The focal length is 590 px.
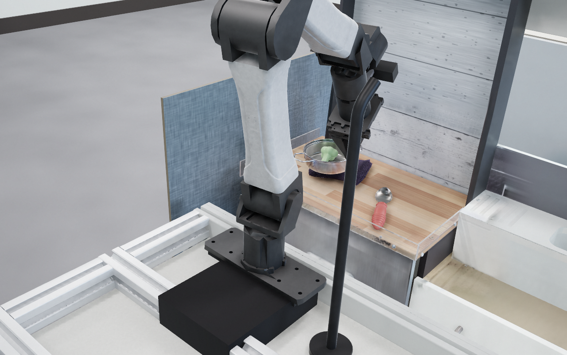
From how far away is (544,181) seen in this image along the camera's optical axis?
1.027 meters

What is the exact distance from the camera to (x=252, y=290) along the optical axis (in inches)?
33.43

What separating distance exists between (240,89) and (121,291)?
0.380 meters

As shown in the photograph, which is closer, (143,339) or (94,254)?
(143,339)

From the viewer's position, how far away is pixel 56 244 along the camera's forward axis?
5.879 ft

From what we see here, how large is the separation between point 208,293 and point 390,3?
24.88 inches

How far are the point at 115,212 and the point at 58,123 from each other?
0.834 meters

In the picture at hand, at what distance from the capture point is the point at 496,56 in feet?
3.272

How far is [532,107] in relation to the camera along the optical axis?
60.46 inches

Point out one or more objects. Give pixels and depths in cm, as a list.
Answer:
- spoon [384, 197]: 109.4 cm

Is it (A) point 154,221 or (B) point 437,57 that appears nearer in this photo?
(B) point 437,57

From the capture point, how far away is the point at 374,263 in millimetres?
1036

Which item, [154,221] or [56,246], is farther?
[154,221]

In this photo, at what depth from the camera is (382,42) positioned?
991 mm

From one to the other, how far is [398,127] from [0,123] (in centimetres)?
200.7

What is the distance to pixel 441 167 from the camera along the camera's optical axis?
3.738 ft

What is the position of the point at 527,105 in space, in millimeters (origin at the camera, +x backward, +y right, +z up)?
(-1544, 639, 187)

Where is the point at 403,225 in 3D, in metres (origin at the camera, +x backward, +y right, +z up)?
(-1.017, 0.207, -0.083)
